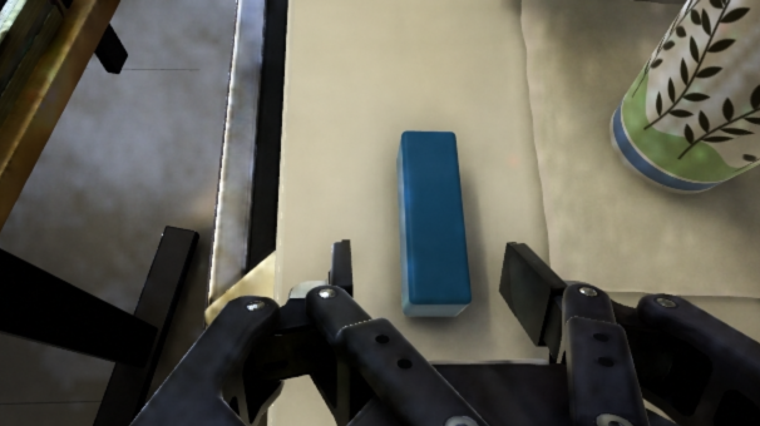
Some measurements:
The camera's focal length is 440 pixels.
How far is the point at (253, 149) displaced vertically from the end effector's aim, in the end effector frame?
up 21 millimetres

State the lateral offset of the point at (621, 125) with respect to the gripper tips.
right 101 millimetres

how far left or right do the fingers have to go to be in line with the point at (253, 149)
left 84 millimetres

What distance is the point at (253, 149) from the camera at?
approximately 271 millimetres

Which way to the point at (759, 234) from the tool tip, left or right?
right

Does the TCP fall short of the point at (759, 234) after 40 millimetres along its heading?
nope

